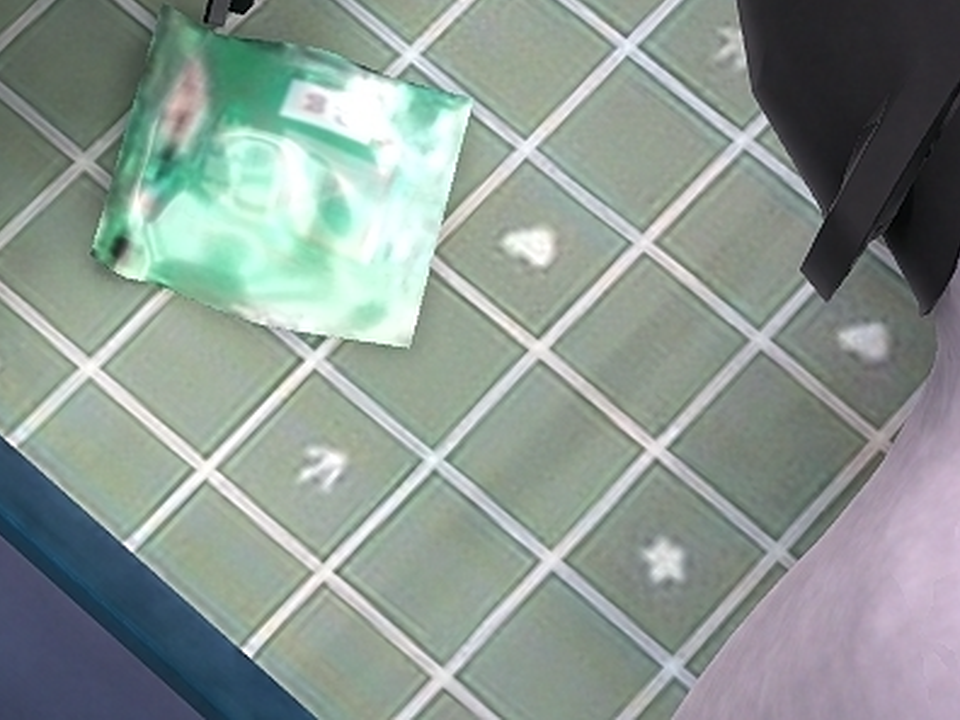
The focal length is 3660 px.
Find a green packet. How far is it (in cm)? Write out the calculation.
Location: (284, 173)
Endpoints: (124, 139), (441, 229)
Size in the image = √((441 − 124)² + (229 − 139)²) = 330 px
True size ≈ 10.4 cm
Depth = focal length × true size / size in the image = 3660 × 10.4 / 330 = 115.3 cm
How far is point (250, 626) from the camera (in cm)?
109.7
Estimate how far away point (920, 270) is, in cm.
45.9
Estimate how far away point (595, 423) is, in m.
1.125
